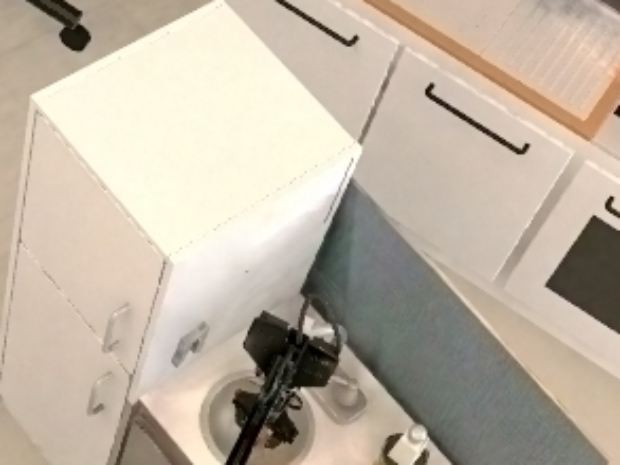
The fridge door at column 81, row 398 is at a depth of 2.3 m.
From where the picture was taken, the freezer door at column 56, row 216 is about 2.1 m away.
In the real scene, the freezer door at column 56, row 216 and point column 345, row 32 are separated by 0.8 m, point to point.
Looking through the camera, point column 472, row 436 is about 2.1 m away.
